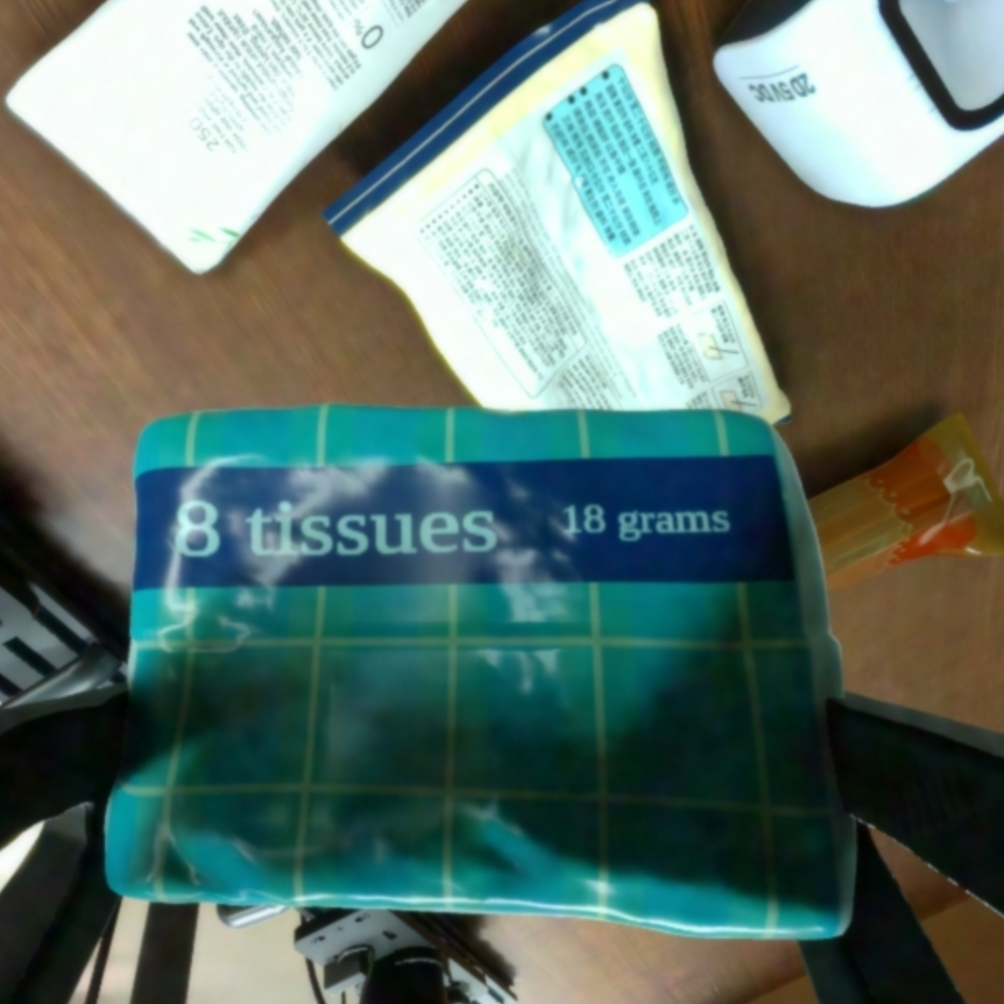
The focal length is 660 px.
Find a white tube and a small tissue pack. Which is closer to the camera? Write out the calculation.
White tube: at (347, 12), depth ≈ 19.5 cm
Small tissue pack: at (605, 617), depth ≈ 6.7 cm
Depths: 6.7 < 19.5
Closer: small tissue pack
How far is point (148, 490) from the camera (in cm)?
7.4
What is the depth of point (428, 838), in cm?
6.4
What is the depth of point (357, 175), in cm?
25.2
